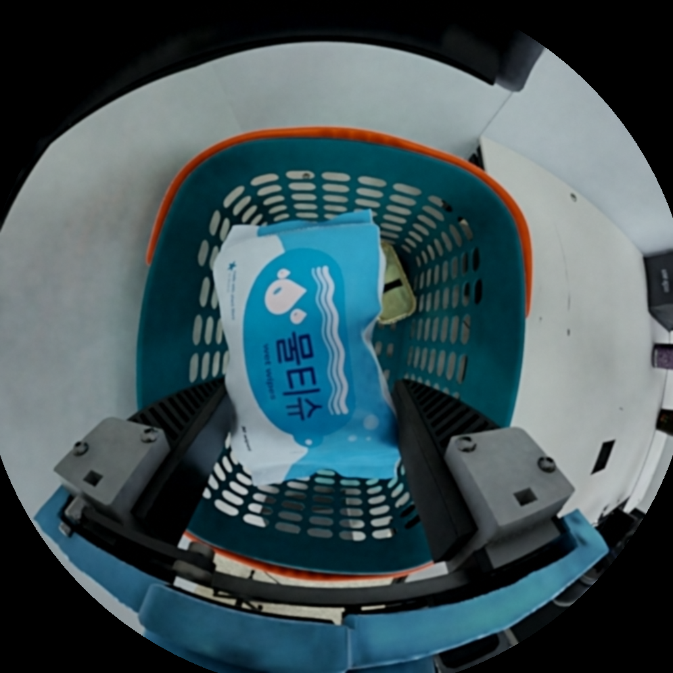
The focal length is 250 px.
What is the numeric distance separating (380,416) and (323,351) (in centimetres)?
3.5

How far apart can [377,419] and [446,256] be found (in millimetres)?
208

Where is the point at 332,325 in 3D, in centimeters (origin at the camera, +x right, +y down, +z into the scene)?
(-0.2, -0.4, 8.9)

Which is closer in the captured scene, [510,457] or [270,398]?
[510,457]

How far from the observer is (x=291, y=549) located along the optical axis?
168 millimetres

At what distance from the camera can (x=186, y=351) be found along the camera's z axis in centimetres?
17.8

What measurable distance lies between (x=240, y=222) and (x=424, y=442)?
0.815 ft

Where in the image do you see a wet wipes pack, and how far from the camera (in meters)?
(280,297), 0.091 meters

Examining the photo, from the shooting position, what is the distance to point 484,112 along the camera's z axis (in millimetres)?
154

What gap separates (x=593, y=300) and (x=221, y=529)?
50.8 cm

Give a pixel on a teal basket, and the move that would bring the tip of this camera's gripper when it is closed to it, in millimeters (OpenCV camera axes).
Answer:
[155, 378], offset (-118, -1, 16)

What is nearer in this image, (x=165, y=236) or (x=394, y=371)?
(x=165, y=236)

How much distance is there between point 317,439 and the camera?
9.3 centimetres

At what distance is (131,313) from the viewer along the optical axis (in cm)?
15.2

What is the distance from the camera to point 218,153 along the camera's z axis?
141 millimetres

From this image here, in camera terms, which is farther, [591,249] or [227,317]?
[591,249]

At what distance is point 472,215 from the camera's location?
0.570ft

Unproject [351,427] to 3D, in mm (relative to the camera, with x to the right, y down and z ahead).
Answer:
(6, 36, 92)

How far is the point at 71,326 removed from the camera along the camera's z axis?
0.301 ft
